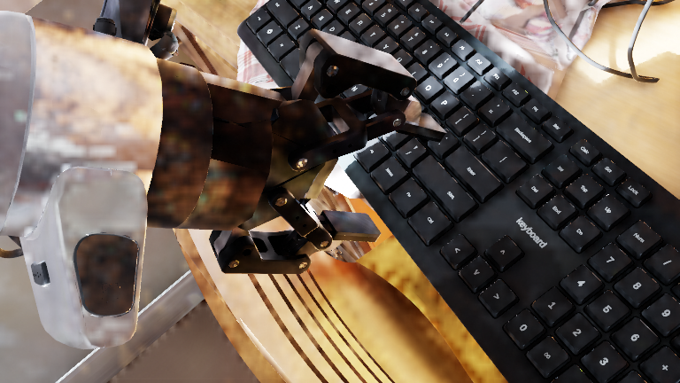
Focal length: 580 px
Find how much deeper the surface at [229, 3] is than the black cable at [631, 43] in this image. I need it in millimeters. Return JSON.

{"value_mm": 254}

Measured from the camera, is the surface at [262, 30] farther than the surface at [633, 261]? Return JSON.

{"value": true}

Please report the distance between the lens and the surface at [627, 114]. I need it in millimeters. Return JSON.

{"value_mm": 391}

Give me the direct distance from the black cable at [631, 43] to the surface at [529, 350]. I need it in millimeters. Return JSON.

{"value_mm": 214}

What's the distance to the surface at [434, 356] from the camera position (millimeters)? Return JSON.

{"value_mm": 662}

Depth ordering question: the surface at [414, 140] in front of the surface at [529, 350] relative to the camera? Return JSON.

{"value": false}

